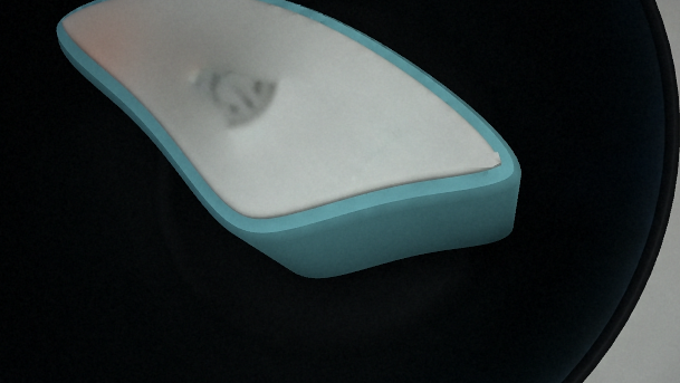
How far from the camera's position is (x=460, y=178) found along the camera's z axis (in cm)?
17.8

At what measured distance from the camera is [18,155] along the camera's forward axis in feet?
0.778

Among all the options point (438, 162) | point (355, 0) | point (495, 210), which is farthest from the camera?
point (355, 0)

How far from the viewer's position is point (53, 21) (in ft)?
0.792

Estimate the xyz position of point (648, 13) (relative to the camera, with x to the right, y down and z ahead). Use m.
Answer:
(0.064, -0.037, 0.191)

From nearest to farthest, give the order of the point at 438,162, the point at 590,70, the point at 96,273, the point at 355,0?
the point at 438,162, the point at 590,70, the point at 96,273, the point at 355,0

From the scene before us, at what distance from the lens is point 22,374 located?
7.88 inches

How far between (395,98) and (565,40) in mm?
72

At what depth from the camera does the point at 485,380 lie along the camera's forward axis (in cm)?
21.8

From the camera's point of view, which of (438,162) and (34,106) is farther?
(34,106)

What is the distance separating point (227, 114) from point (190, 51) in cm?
1.6

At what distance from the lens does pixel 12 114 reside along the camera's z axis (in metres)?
0.236

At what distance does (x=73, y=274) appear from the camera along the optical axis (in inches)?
9.47

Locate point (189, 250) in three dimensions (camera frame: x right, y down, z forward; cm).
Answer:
(-4.4, 1.7, 26.4)

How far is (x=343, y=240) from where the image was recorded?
199 mm

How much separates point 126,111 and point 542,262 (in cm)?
11.0

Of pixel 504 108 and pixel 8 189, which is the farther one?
pixel 504 108

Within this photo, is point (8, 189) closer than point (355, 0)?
Yes

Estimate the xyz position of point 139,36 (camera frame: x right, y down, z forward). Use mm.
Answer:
(-42, -33, 193)

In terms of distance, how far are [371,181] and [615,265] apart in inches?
2.37

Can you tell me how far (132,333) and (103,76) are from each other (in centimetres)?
7.7

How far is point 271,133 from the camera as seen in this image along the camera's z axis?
18.3 cm
